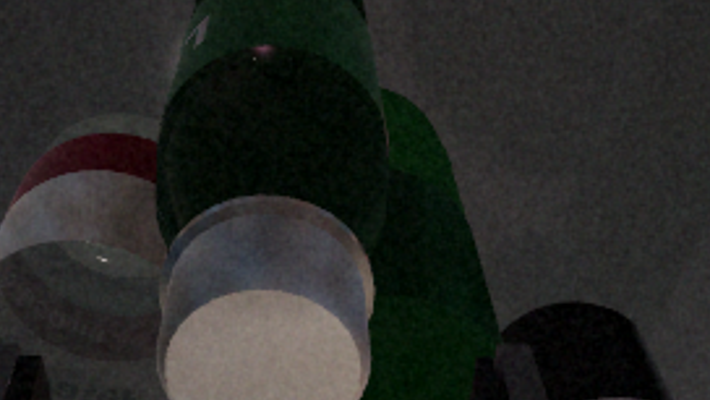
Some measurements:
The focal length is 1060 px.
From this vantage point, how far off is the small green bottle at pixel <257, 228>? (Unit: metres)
0.149
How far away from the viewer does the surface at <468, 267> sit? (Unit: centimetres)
22.7
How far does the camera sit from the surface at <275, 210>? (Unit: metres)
0.153
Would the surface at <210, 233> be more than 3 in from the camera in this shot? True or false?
True
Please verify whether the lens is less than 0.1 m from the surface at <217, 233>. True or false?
False
